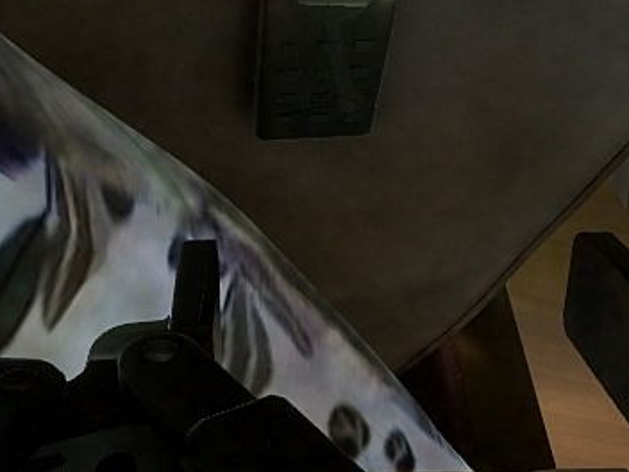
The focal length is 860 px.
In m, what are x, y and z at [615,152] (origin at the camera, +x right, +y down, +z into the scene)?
(0.157, -0.044, 0.463)

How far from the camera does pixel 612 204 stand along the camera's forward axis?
115.5 cm

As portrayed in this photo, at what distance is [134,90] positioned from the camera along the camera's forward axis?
1.220ft

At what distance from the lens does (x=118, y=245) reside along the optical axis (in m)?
0.199

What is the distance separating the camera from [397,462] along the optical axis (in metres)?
0.313

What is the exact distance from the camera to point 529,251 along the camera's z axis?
521 millimetres

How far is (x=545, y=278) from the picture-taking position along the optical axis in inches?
49.79

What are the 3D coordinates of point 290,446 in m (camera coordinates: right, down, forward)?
(-0.003, 0.022, 0.092)

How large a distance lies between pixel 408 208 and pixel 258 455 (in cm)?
38.2

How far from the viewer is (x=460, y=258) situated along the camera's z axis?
1.683 ft

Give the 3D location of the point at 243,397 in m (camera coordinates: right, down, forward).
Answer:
(-0.009, 0.020, 0.107)

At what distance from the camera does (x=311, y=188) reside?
443 mm

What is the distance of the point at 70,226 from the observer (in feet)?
0.574
